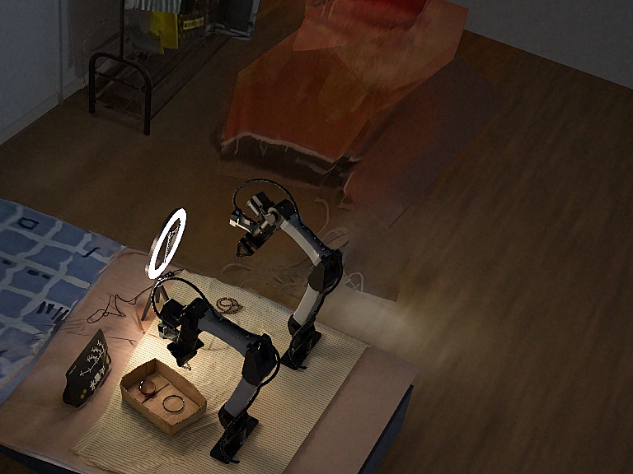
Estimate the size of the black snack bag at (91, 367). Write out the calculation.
Physical size: about 23.6 cm
Endpoints: (64, 403), (107, 346)
Size in pixels = sqrt((107 - 64)^2 + (403 - 346)^2) = 71 px
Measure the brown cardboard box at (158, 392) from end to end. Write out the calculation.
Physical size: about 26.6 cm
Endpoints: (131, 370), (193, 420)
Size in pixels = sqrt((193 - 131)^2 + (420 - 370)^2) = 80 px
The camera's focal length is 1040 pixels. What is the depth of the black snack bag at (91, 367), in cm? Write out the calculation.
Distance = focal length * physical size / size in pixels = 1040 * 23.6 / 71 = 345.7 cm
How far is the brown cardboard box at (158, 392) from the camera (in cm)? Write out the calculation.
Distance = focal length * physical size / size in pixels = 1040 * 26.6 / 80 = 345.8 cm
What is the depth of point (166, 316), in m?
3.091
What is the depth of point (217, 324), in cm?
299.3
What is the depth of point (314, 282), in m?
3.322
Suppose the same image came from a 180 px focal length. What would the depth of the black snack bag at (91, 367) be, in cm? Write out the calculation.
Distance = focal length * physical size / size in pixels = 180 * 23.6 / 71 = 59.8 cm
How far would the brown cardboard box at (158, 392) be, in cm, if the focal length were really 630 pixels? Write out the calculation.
Distance = focal length * physical size / size in pixels = 630 * 26.6 / 80 = 209.5 cm
